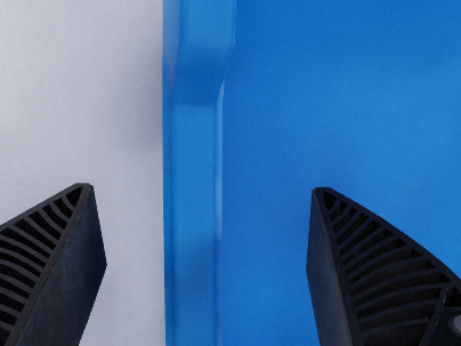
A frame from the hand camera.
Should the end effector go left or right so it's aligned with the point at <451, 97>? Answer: Pretty sure it's right.
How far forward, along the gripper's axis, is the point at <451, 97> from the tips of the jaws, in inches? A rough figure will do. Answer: Around 4 inches forward.
